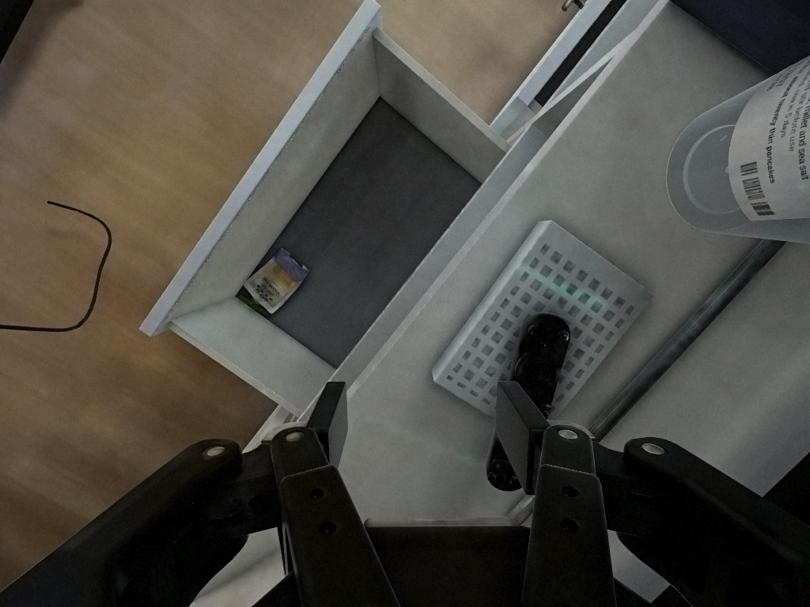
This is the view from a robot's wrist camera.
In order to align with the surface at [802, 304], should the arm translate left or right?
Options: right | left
right
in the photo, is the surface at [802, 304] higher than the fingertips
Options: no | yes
yes
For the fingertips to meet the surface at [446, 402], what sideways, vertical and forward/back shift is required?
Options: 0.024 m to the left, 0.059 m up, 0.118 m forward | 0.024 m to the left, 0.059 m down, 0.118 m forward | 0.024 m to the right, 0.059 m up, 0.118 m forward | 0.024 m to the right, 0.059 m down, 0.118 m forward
0.024 m to the right, 0.059 m down, 0.118 m forward
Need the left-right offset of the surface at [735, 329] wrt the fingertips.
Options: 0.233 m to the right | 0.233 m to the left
0.233 m to the right
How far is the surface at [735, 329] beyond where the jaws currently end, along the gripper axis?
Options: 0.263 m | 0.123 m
0.123 m
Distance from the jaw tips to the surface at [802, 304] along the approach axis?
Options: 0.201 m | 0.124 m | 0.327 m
0.124 m
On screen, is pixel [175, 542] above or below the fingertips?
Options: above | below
below
